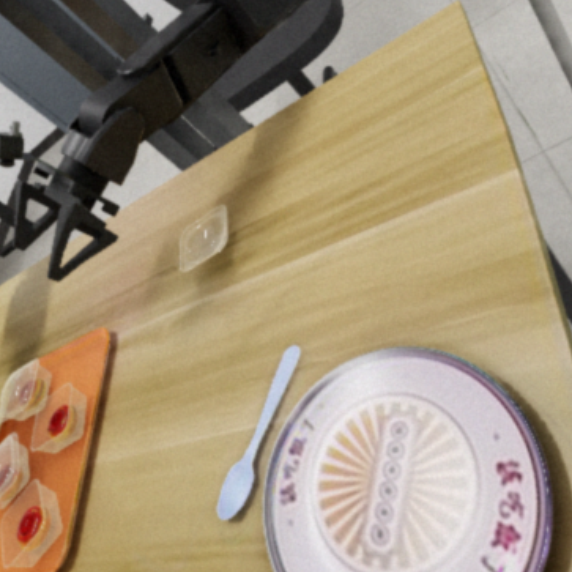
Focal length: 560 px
Could you work out the distance between pixel column 426, row 10 and the white printed plate located at column 386, row 542? A rough figure will do. Write numbers in words.
Answer:
seventy-seven inches
Could you work out the distance between the light blue plastic spoon located at column 234, row 479 and the clear plastic dessert box located at column 11, row 517? A rough figure will do. Write numbers in words.
Answer:
twelve inches
Could you work out the distance between the clear container lid located at column 197, row 248 and pixel column 133, row 70? A rough figure will do. Write numbers in words.
Answer:
nine inches
Could you work out the distance between pixel column 191, row 550 and pixel column 286, row 118? A rough figure will do. Write numbers in words.
Answer:
twenty inches
Could you work out the distance between pixel column 571, row 564 and pixel column 166, row 142? A rough figure will do. Write numbers in words.
Answer:
thirty-five inches
I want to know how far the clear container lid located at column 197, row 248 is from the camera. A rough figure will do. Write numbers in words.
Answer:
twenty-seven inches
how far past the white printed plate located at column 386, row 542 is the clear plastic dessert box located at column 11, row 517, depth-wise
A rough figure will do. Write numbers in words.
Answer:
nine inches
Find the distance between the light blue plastic spoon located at column 234, row 479 and the camera. A rough figure will do. Write numbers in words.
Answer:
nineteen inches
